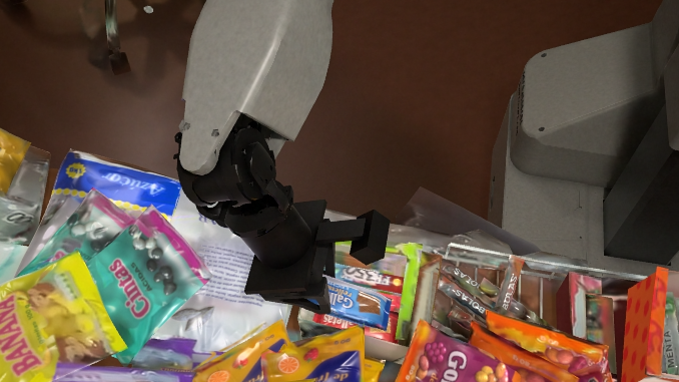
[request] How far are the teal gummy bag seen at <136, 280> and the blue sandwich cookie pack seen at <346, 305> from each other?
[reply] 21.6 centimetres
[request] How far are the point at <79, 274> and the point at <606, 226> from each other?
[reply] 97.3 centimetres
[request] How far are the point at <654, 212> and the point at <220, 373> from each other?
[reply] 81.1 centimetres
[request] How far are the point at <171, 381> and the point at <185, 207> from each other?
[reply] 21.3 centimetres
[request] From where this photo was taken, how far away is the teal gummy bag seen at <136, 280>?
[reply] 77.6 centimetres
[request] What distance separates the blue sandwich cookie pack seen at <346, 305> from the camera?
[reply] 79.8 centimetres
